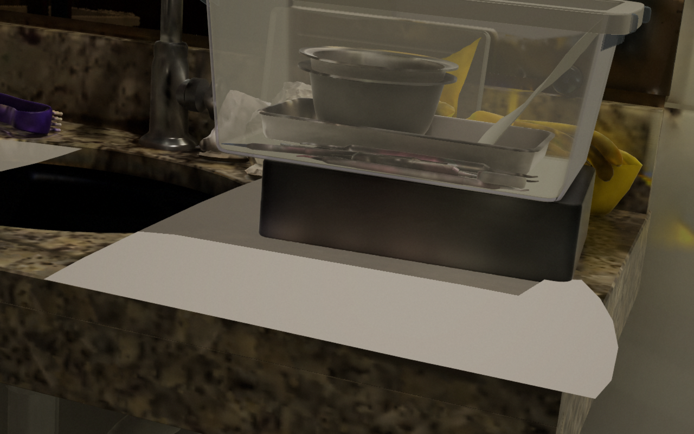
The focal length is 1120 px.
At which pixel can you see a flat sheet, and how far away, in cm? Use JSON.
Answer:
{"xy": [11, 159], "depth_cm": 89.5}

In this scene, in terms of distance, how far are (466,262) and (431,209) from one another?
0.040 metres

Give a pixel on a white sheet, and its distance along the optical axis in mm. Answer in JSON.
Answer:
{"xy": [216, 283], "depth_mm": 633}

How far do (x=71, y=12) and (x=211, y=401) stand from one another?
0.578 metres

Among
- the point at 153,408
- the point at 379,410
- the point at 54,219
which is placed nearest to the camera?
the point at 379,410

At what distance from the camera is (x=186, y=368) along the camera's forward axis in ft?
1.983

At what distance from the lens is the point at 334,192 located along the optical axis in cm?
71.4

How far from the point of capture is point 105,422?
115.8 centimetres

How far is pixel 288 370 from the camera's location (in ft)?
1.912

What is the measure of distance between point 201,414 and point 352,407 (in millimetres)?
89

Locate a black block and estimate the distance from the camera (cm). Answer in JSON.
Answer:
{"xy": [438, 222], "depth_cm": 69.9}

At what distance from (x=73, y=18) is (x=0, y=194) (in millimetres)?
191

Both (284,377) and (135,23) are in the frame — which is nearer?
(284,377)

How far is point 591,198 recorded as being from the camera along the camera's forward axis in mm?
783

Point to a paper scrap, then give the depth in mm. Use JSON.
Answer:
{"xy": [210, 153], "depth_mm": 955}

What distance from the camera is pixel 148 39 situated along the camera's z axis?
3.439 ft

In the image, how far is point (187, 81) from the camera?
38.90 inches

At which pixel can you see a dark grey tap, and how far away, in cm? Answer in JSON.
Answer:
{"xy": [173, 69], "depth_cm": 97.9}

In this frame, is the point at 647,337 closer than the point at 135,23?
Yes

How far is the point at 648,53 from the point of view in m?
0.889

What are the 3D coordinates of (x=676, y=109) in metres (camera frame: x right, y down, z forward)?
(0.263, -0.085, 0.897)

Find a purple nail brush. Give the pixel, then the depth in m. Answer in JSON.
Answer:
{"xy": [32, 112], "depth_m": 0.981}

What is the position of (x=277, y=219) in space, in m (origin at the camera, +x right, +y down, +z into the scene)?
(-0.045, 0.002, 0.729)
